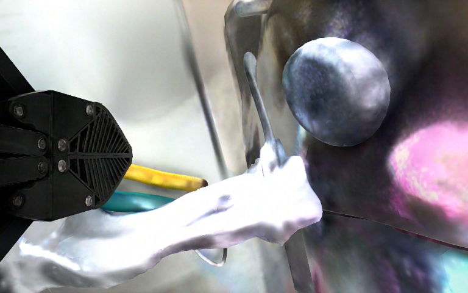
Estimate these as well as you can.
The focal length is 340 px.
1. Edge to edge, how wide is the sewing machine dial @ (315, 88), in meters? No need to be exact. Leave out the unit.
0.05
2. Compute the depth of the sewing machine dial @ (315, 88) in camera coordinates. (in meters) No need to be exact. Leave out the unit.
0.16
